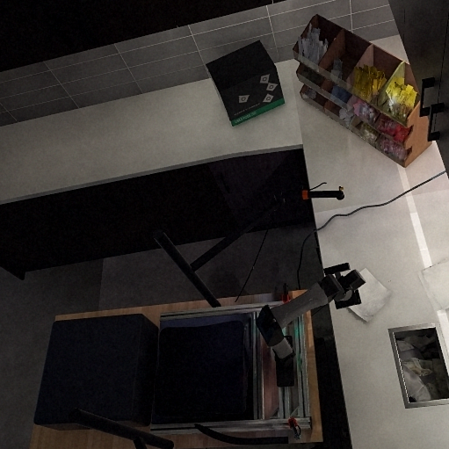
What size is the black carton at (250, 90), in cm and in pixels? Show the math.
Actual size ≈ 33.8 cm
Endpoints: (233, 51), (261, 114)
Size in the image = √((261 - 233)² + (114 - 51)²) = 69 px
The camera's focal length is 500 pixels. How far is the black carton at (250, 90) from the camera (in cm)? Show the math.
Distance from the camera = focal length · actual size / size in the image = 500 · 33.8 / 69 = 244.9 cm
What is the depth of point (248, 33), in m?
2.582
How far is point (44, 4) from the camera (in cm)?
200.1
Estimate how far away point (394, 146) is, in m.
2.253
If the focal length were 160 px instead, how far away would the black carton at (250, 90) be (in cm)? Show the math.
Distance from the camera = focal length · actual size / size in the image = 160 · 33.8 / 69 = 78.4 cm
